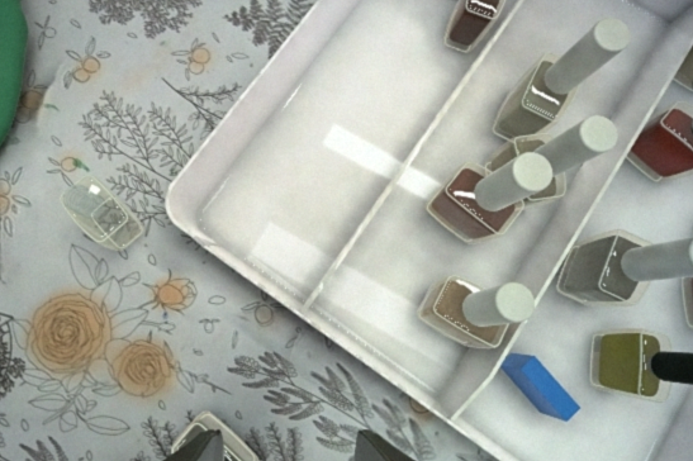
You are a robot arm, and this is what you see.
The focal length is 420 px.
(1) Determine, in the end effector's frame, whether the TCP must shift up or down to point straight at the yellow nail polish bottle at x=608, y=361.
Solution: Move the gripper down.
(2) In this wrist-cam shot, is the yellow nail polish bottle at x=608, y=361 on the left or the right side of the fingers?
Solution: Right, as far as I can tell.
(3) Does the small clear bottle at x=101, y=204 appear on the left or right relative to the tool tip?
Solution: For the small clear bottle at x=101, y=204, it's left.
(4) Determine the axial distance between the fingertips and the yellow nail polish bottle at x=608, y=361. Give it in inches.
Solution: About 2.6 in along the axis.
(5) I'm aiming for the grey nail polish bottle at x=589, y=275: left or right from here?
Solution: From what I can see, right.
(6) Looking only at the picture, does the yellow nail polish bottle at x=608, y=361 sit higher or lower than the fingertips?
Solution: The yellow nail polish bottle at x=608, y=361 is higher in the picture.
